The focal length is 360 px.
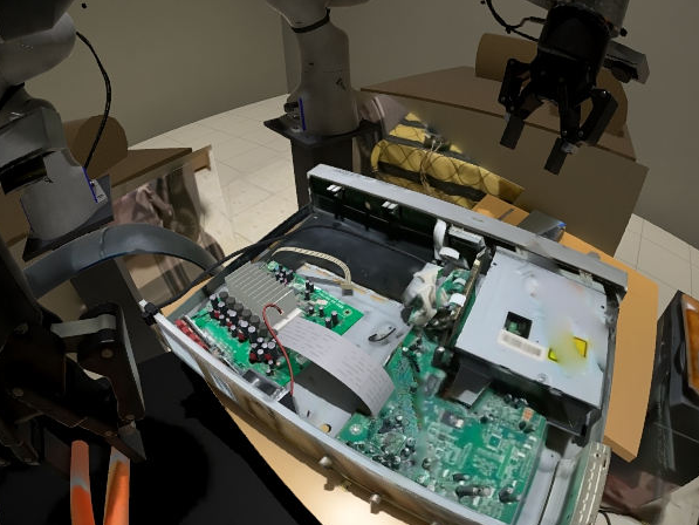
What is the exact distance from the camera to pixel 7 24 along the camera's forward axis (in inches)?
3.58

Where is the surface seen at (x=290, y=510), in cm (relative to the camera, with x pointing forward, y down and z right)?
(32.8, 26.9, -6.2)

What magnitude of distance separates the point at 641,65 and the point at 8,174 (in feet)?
1.78

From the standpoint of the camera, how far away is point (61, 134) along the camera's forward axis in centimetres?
14.4

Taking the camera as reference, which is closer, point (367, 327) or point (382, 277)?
point (367, 327)

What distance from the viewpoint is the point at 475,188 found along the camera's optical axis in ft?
2.71

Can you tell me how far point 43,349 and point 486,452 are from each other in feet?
0.97

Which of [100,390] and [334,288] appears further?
[334,288]

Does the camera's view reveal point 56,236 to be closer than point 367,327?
No

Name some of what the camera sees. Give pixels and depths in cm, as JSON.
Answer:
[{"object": "cutters", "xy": [112, 498], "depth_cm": 13.6}]

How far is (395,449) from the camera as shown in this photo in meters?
0.25

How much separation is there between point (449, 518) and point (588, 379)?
0.17 meters

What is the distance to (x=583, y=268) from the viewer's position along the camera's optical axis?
1.102 ft

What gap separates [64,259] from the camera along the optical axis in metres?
0.34

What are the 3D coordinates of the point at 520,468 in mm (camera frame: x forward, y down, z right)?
(234, 163, 136)

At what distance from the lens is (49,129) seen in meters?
0.12

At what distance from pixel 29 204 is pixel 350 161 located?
73.1cm

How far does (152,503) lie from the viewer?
1.039 ft
